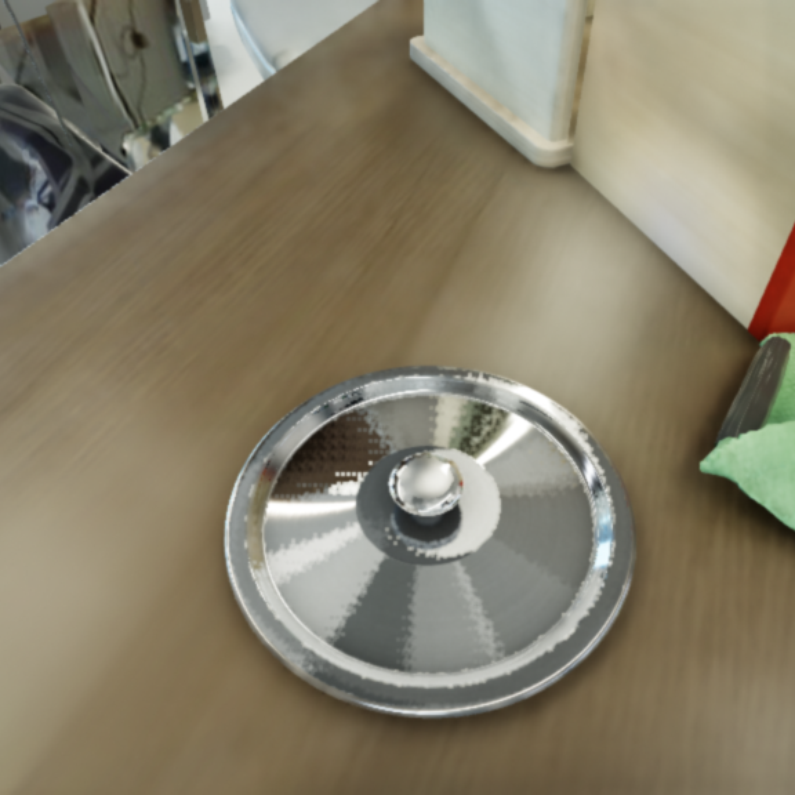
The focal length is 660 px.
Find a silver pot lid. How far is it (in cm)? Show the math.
Location: (476, 530)
Edges: (224, 541), (635, 541)
Apparent size = 635 − 224 = 411 px
True size ≈ 9.6 cm
Distance = focal length × true size / apparent size = 660 × 9.6 / 411 = 15.4 cm
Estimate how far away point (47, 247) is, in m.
0.256
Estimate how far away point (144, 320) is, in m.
0.222
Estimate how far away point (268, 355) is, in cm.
20.8
